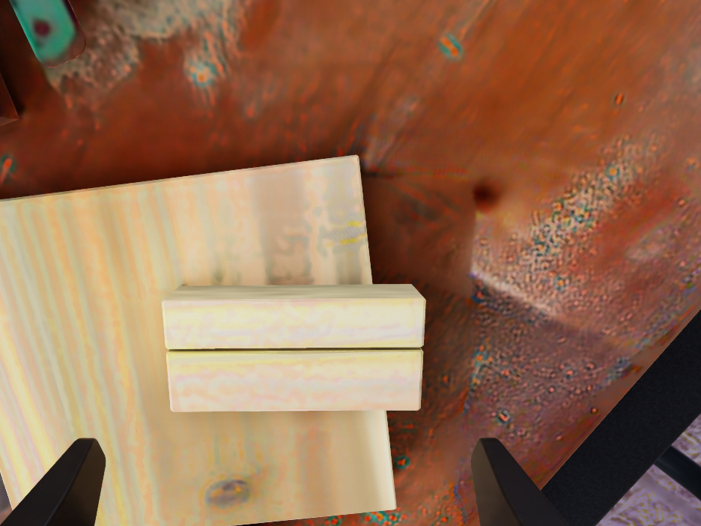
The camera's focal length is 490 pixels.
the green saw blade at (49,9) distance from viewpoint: 11 centimeters
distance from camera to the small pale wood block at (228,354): 14 centimeters
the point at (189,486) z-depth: 16 centimeters
